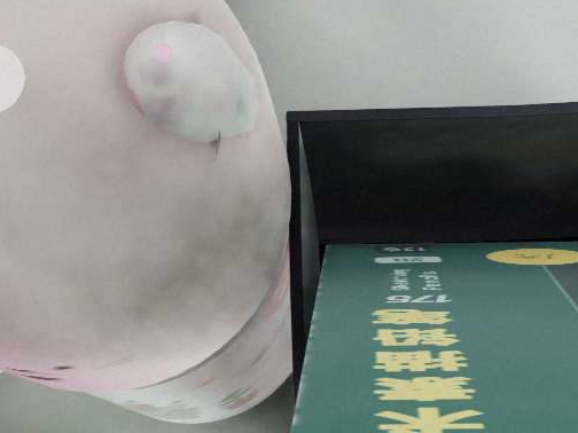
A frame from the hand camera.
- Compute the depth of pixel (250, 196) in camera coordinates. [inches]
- Estimated at 6.8 inches.
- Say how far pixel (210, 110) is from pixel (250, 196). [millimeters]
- About 18 millimeters.
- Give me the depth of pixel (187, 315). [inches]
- About 7.0 inches from the camera.
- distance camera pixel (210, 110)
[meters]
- Maybe 0.157 meters.
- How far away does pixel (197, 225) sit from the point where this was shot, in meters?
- 0.163 meters, roughly.
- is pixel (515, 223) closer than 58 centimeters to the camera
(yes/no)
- yes
